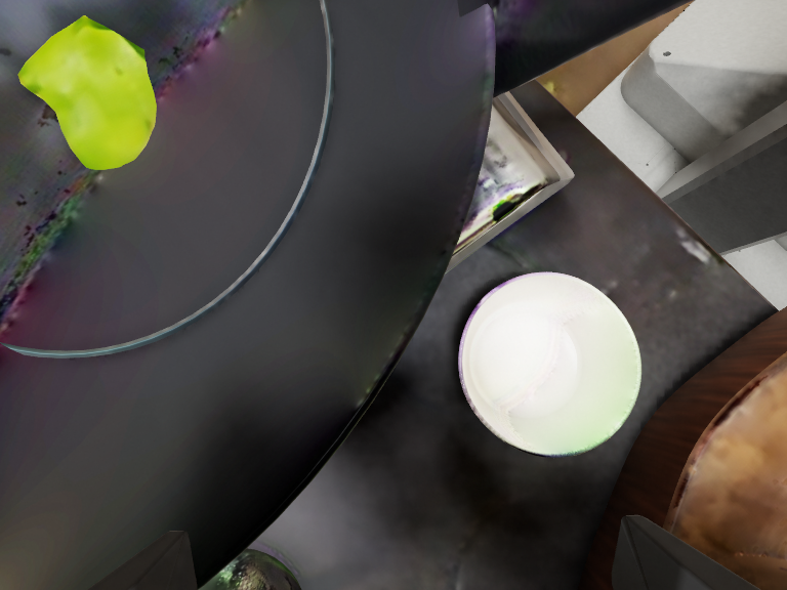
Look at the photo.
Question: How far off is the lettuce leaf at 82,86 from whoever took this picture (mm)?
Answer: 245 mm.

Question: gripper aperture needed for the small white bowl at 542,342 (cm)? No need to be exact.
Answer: 11 cm.

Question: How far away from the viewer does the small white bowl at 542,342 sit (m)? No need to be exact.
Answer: 0.37 m.

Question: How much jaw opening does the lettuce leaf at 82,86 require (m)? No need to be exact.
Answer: 0.07 m.

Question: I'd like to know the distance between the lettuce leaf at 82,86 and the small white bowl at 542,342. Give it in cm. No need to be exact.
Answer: 31 cm.

